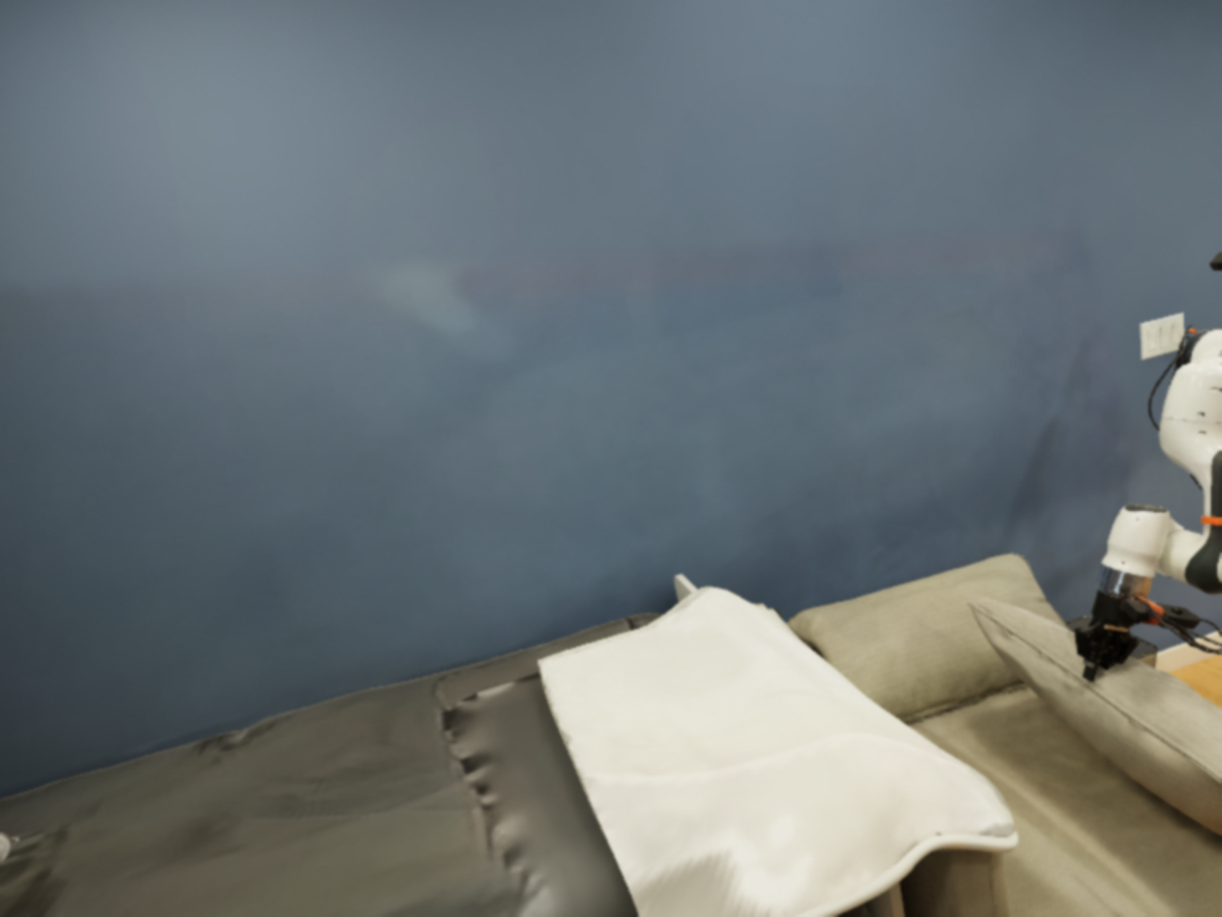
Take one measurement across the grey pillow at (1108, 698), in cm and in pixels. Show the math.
Physical span ≈ 19.2 cm
Endpoints: (1082, 736), (1137, 659)
Apparent span = √((1137 − 1082)² + (736 − 659)²) = 95 px
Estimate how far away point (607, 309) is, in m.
2.038
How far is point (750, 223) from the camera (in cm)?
208.5
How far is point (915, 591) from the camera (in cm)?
217.4
